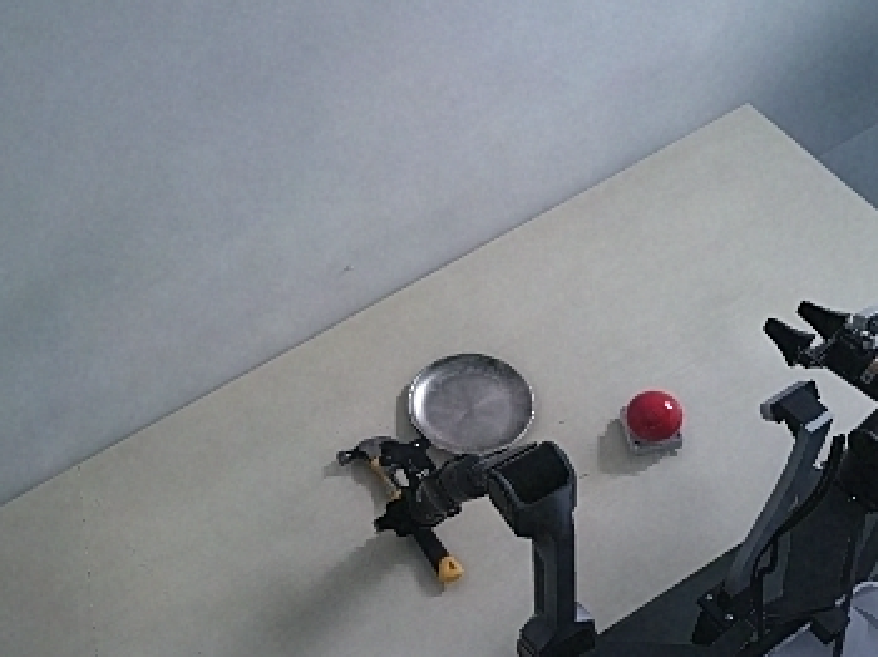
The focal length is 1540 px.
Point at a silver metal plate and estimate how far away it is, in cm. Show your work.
Position in the image: (475, 409)
Opposite edges: (406, 404), (534, 404)
Size in the image = 534 − 406 = 128 px
Actual size ≈ 20.5 cm
Depth = focal length × actual size ÷ size in the image = 1540 × 20.5 ÷ 128 = 246.6 cm
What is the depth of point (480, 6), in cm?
222.8
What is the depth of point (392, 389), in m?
2.508
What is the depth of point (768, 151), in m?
2.794
